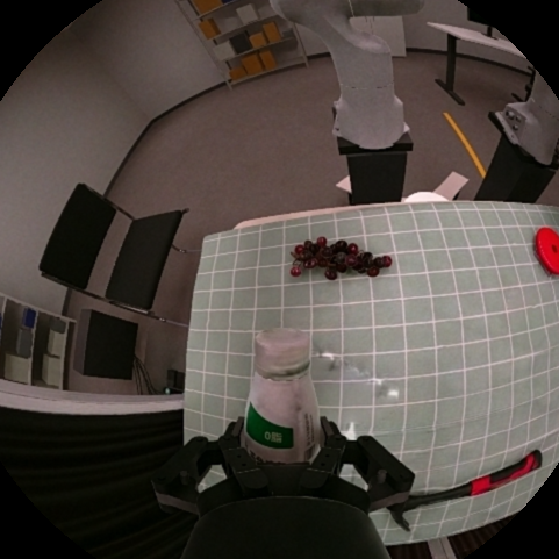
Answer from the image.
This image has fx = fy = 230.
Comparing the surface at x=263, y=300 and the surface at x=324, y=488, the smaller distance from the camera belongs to the surface at x=324, y=488.
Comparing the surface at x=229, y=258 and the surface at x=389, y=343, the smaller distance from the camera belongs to the surface at x=389, y=343.
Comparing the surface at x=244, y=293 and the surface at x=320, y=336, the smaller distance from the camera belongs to the surface at x=320, y=336.
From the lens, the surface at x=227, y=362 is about 36.6 cm away.
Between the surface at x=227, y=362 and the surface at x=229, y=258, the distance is 19.6 cm.
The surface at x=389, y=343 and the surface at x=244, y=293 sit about 25.4 cm from each other.
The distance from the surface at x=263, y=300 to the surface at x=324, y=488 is 32.0 cm.
